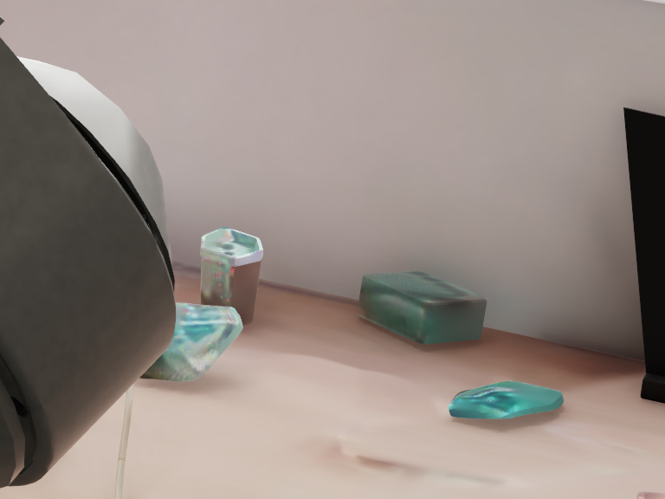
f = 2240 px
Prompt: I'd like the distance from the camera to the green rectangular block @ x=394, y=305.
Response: 1.40 metres

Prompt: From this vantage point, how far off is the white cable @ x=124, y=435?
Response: 1.18 metres

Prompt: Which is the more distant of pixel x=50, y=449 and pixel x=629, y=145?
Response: Pixel x=629, y=145

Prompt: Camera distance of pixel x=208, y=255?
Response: 1.38 metres

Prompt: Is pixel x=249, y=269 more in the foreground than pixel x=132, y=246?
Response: No

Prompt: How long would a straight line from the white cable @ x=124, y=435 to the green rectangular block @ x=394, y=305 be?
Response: 0.27 metres

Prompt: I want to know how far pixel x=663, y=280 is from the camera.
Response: 1.35 metres

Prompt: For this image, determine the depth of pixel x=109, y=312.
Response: 0.60 metres

